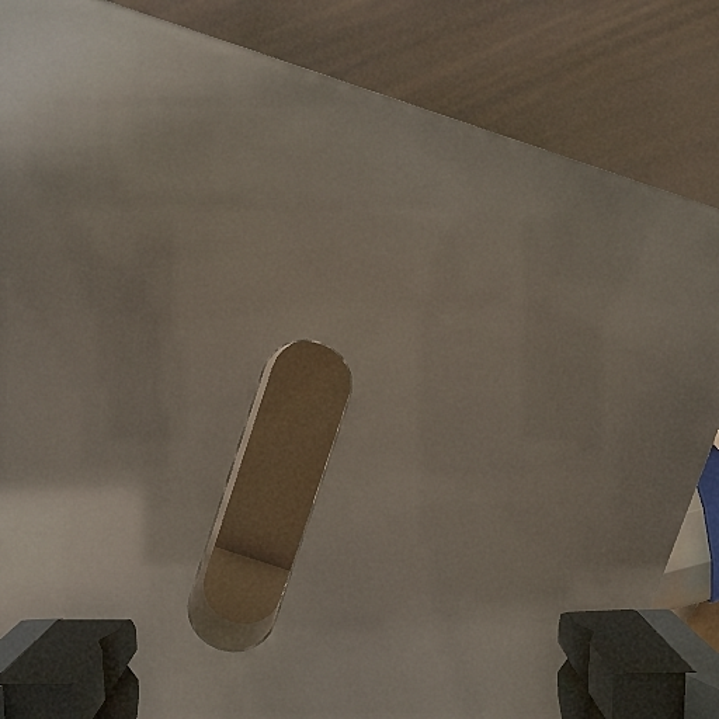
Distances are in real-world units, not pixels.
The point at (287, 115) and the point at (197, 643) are 9.7 cm apart.
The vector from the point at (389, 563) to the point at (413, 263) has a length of 5.5 cm.
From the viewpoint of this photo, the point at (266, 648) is 10.7 cm away.
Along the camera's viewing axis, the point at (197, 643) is 10.7 cm out.
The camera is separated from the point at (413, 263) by 10.2 cm.
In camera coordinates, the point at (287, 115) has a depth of 10.0 cm.
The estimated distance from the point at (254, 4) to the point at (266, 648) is 20.8 cm.
